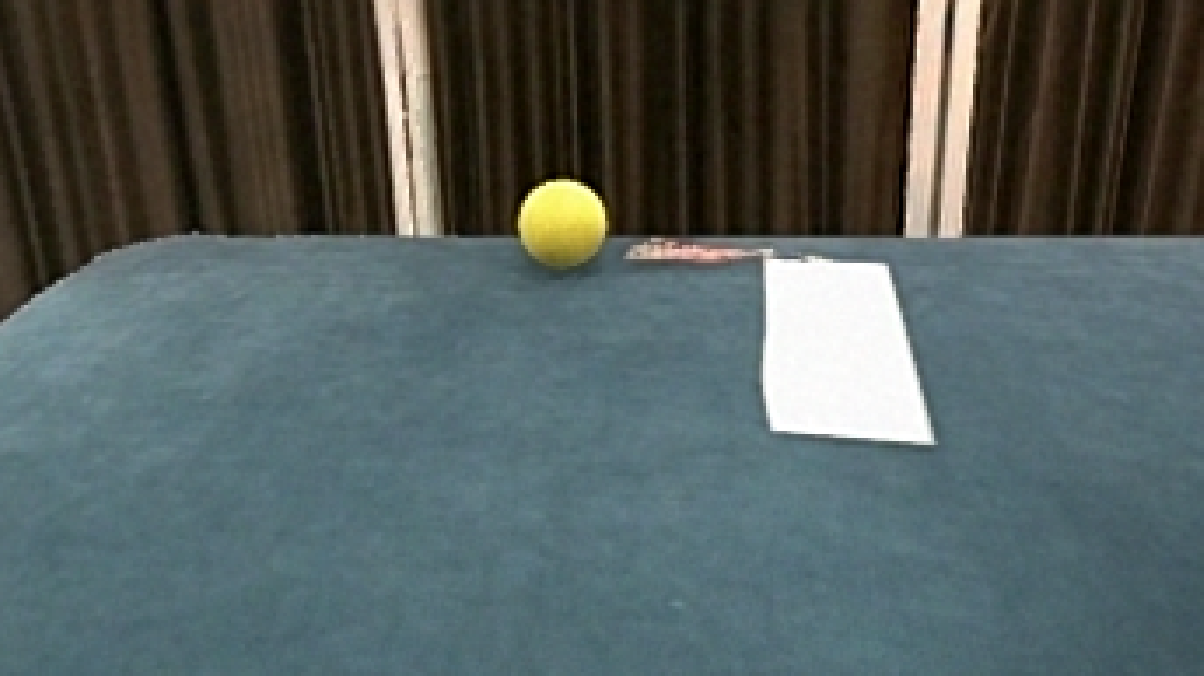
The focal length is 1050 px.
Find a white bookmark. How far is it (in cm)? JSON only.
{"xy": [838, 369], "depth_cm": 49.4}
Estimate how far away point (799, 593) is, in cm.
34.6
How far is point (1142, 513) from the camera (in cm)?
37.8
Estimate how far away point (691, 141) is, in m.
1.139
